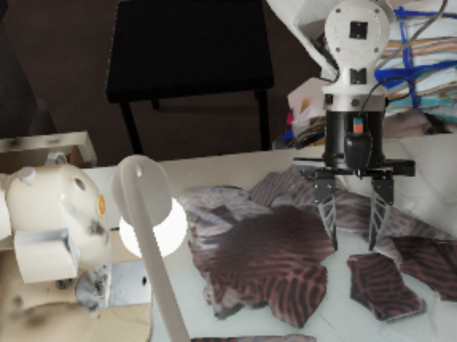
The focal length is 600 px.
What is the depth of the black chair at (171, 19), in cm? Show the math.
Physical size ≈ 41.8 cm
Endpoints: (115, 22), (265, 16)
Size in the image = √((265 - 115)² + (22 - 16)²) = 150 px
Depth = focal length × physical size / size in the image = 600 × 41.8 / 150 = 167.2 cm
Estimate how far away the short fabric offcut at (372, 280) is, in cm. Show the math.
Physical size ≈ 10.1 cm
Endpoints: (354, 254), (397, 316)
Size in the image = √((397 - 354)² + (316 - 254)²) = 75 px
Depth = focal length × physical size / size in the image = 600 × 10.1 / 75 = 80.8 cm
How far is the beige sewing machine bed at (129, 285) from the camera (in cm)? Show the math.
Physical size ≈ 5.9 cm
Endpoints: (129, 262), (129, 305)
Size in the image = 305 - 262 = 43 px
Depth = focal length × physical size / size in the image = 600 × 5.9 / 43 = 82.3 cm
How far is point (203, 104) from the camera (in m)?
2.086
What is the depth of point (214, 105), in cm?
208.1
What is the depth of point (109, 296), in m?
0.763
